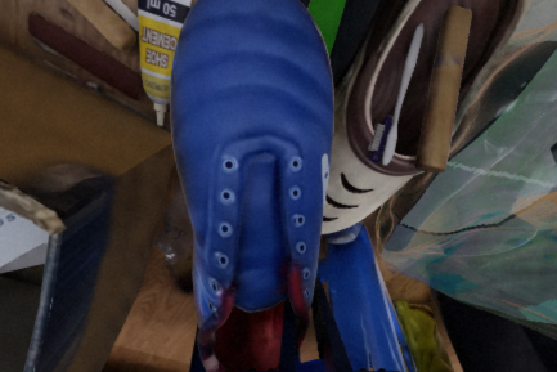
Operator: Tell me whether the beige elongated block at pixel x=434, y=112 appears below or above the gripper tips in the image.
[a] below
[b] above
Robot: [b] above
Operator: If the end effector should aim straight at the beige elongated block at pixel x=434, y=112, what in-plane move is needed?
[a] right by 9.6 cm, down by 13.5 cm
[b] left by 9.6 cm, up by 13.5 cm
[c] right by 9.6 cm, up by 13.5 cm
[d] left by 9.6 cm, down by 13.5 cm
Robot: [c] right by 9.6 cm, up by 13.5 cm
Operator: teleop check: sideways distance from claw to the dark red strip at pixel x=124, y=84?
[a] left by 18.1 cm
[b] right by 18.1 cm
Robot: [a] left by 18.1 cm
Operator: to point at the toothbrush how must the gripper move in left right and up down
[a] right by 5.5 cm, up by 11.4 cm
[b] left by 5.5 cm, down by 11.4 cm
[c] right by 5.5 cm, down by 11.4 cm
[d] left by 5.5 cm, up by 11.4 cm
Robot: [a] right by 5.5 cm, up by 11.4 cm
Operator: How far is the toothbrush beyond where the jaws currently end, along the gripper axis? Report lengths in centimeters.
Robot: 1.4 cm
